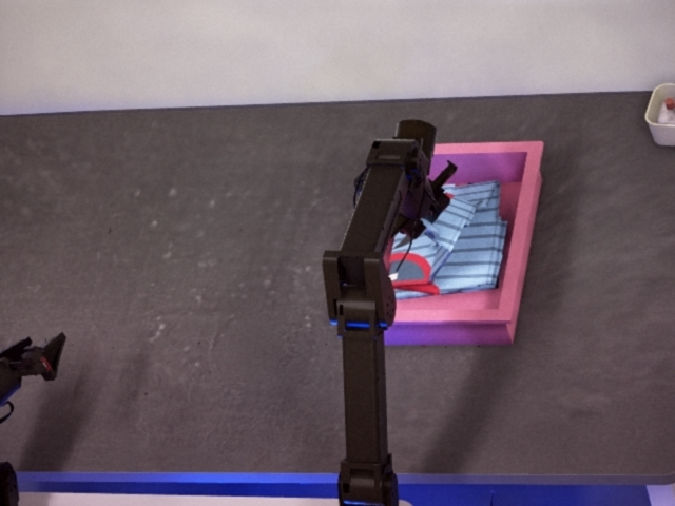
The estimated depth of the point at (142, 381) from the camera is 4.38 metres.
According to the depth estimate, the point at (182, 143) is 4.71 metres from the camera.
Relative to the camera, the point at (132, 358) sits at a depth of 4.42 metres.
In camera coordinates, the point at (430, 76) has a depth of 4.60 metres.
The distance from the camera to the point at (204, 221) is 4.58 metres.
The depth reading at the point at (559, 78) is 4.54 metres.
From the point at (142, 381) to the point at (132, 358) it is 0.05 metres.
